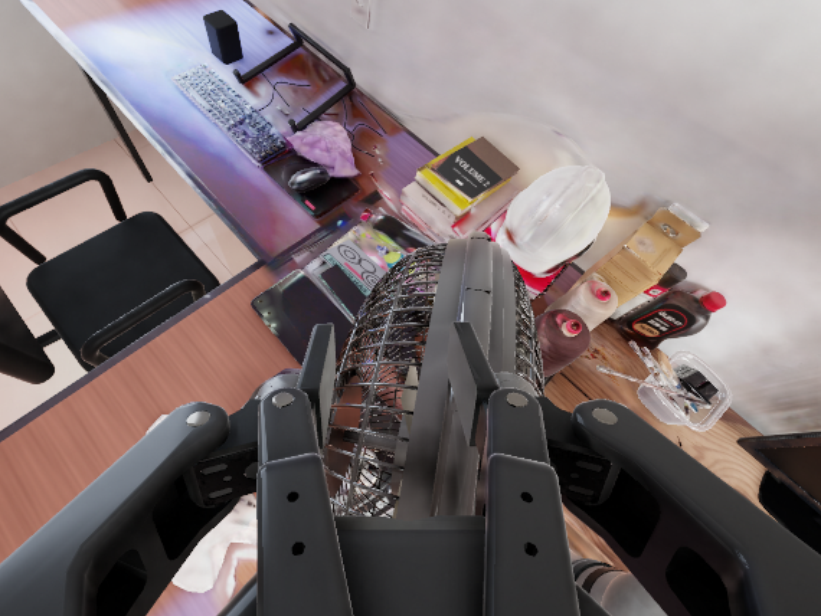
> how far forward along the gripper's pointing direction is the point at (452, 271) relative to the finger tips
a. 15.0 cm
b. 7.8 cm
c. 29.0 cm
a. 15.0 cm
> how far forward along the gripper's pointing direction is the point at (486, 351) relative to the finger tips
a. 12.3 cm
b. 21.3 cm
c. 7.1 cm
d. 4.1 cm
c. 7.1 cm
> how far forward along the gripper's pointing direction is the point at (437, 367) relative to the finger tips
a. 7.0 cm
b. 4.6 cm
a. 7.0 cm
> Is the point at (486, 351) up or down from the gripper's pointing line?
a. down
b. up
a. down
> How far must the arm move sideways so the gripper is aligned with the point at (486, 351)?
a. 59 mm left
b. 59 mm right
b. 59 mm right
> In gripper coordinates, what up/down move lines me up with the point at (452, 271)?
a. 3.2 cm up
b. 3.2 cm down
b. 3.2 cm down
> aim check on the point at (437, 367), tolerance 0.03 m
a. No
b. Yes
a. No
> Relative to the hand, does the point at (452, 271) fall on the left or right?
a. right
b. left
a. right
